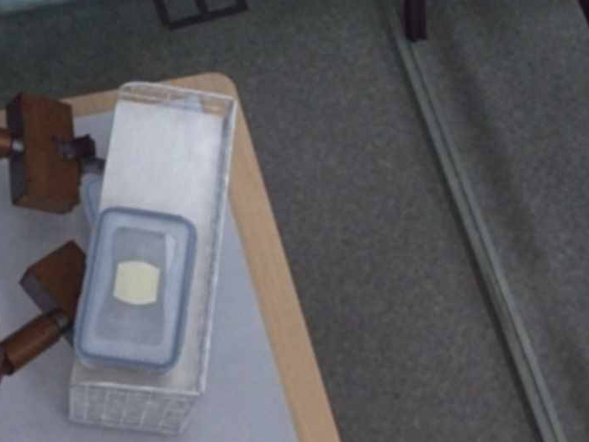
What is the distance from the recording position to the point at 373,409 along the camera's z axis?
230.0cm

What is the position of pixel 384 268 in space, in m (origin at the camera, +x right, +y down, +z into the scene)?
(0.180, 0.094, 2.404)

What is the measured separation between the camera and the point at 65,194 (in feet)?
5.164

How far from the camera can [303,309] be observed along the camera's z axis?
2346 mm

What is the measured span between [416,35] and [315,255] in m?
0.530

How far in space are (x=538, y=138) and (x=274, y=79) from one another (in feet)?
1.910

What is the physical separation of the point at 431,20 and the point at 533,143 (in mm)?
355

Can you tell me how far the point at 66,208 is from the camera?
159.5 centimetres

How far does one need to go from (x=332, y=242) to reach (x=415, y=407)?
36.1cm

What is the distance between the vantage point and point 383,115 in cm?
252.4

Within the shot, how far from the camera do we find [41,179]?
61.27 inches

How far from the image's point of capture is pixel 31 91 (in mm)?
2410

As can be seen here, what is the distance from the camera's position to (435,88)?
256.7 centimetres

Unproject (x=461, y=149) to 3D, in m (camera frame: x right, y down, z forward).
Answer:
(0.355, -0.153, 2.526)

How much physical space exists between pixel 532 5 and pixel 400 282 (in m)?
0.749

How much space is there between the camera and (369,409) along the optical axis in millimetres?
2299

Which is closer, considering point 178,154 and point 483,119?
point 178,154

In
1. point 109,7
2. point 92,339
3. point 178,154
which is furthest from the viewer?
point 109,7

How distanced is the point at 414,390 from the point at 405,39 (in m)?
0.756

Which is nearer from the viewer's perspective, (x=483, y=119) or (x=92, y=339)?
(x=92, y=339)

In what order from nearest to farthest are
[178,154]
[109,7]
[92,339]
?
[92,339], [178,154], [109,7]

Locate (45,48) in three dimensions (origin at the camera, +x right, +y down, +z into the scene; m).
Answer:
(-0.523, -0.363, 2.449)
